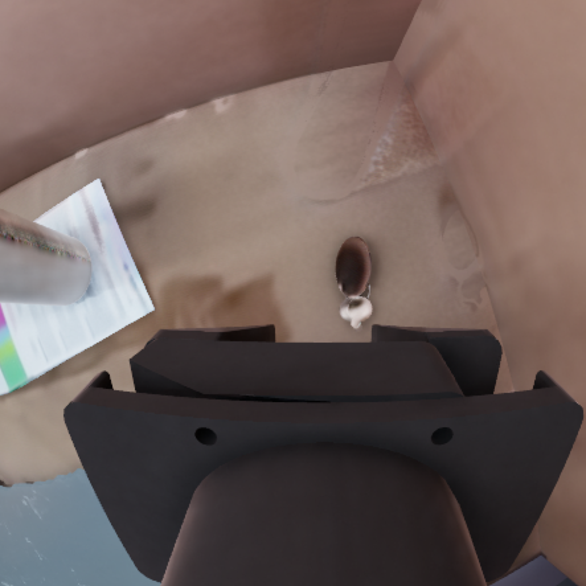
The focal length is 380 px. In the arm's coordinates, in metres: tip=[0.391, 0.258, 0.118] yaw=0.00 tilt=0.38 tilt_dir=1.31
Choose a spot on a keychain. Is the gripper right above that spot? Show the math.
Keychain: pixel (352, 275)
Going straight down, the gripper lands at: (304, 325)
Offset right in the picture ~ 0.038 m
Offset up in the picture ~ 0.041 m
Picture right, in the arm's axes = (cos(yaw), sin(yaw)) = (cos(0.00), sin(0.00)) = (1.000, 0.000)
Picture up, in the arm's axes = (-sin(yaw), cos(yaw)) = (0.000, 1.000)
Move = offset right * picture right + offset up * picture up = 0.038 * (1.000, 0.000) + 0.041 * (0.000, 1.000) = (0.038, 0.041) m
Goal = tip + move = (0.391, 0.258) + (0.038, 0.041) = (0.429, 0.299) m
Length of the move = sqrt(0.038**2 + 0.041**2) = 0.056 m
Lined up (within 0.02 m)? 0.056 >= 0.02, so no
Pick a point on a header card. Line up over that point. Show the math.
Header card: pixel (29, 339)
Going straight down, the gripper lands at: (304, 325)
Offset right in the picture ~ -0.270 m
Offset up in the picture ~ -0.021 m
Picture right, in the arm's axes = (cos(yaw), sin(yaw)) = (cos(0.00), sin(0.00)) = (1.000, 0.000)
Picture up, in the arm's axes = (-sin(yaw), cos(yaw)) = (0.000, 1.000)
Move = offset right * picture right + offset up * picture up = -0.270 * (1.000, 0.000) + (-0.021) * (0.000, 1.000) = (-0.270, -0.021) m
Goal = tip + move = (0.391, 0.258) + (-0.270, -0.021) = (0.121, 0.237) m
Length of the move = sqrt((-0.270)**2 + (-0.021)**2) = 0.271 m
Already lined up (within 0.02 m)? 0.271 >= 0.02, so no
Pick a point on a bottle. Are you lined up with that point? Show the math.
Bottle: pixel (62, 266)
Going straight down, the gripper lands at: (304, 325)
Offset right in the picture ~ -0.193 m
Offset up in the picture ~ 0.043 m
Picture right, in the arm's axes = (cos(yaw), sin(yaw)) = (cos(0.00), sin(0.00)) = (1.000, 0.000)
Picture up, in the arm's axes = (-sin(yaw), cos(yaw)) = (0.000, 1.000)
Move = offset right * picture right + offset up * picture up = -0.193 * (1.000, 0.000) + 0.043 * (0.000, 1.000) = (-0.193, 0.043) m
Goal = tip + move = (0.391, 0.258) + (-0.193, 0.043) = (0.198, 0.301) m
Length of the move = sqrt((-0.193)**2 + 0.043**2) = 0.198 m
Lined up (within 0.02 m)? 0.198 >= 0.02, so no
